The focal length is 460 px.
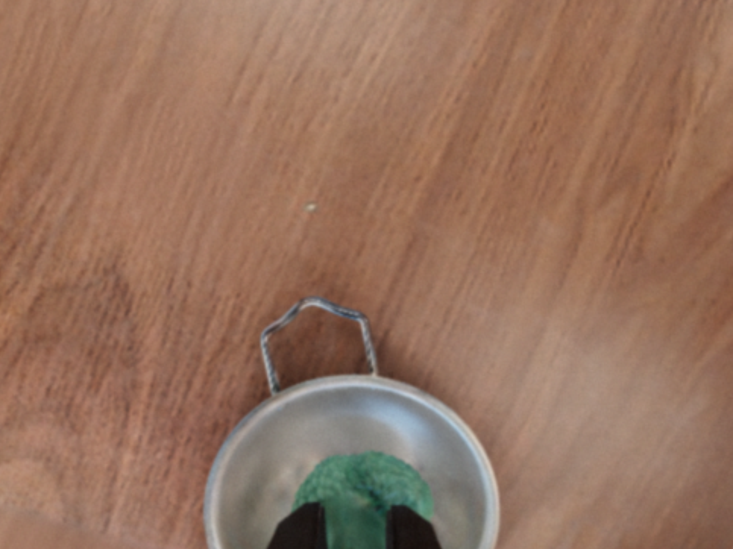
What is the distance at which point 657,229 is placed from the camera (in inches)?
6.52

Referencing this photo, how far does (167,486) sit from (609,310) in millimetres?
183

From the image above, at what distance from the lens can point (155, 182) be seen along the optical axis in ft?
0.542

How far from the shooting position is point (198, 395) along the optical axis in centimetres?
17.4

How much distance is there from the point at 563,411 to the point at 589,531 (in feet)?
0.171

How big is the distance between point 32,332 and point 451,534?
6.78 inches

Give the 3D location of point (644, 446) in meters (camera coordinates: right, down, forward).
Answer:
(0.109, 0.068, 0.176)

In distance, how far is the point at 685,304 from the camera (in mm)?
169

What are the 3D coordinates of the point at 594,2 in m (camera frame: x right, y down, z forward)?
(0.079, -0.094, 0.157)

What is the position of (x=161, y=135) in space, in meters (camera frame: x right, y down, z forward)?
(-0.072, -0.049, 0.163)

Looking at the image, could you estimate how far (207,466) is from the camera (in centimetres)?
17.8

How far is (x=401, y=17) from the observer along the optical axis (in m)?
0.158

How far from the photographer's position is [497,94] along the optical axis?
0.160 meters

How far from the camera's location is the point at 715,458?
0.578 ft

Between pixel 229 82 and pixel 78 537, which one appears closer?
pixel 229 82

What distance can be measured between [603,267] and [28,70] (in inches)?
8.52

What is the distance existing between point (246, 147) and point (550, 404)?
0.487ft

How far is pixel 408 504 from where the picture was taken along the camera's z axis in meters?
0.136

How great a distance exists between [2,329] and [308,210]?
0.123 m
